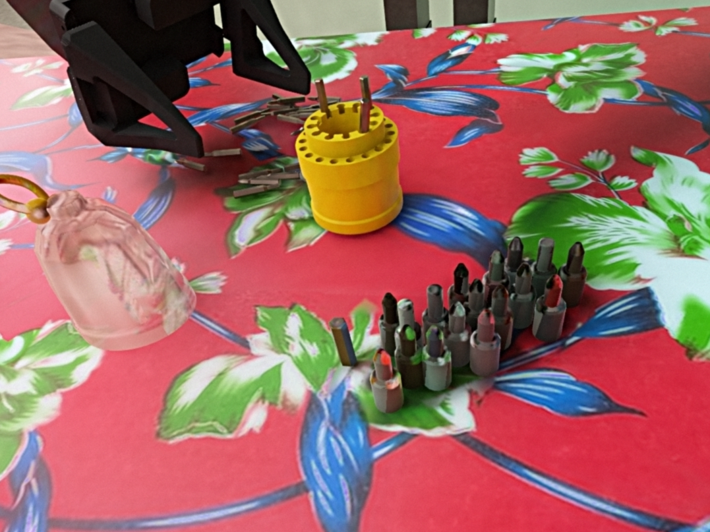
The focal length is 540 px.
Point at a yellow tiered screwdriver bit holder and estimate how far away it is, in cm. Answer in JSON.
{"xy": [345, 182], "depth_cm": 25.5}
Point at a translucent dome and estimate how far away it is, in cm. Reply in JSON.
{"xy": [99, 291], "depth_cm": 22.5}
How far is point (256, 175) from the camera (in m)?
0.326
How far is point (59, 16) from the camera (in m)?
0.282
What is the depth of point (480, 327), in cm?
19.6
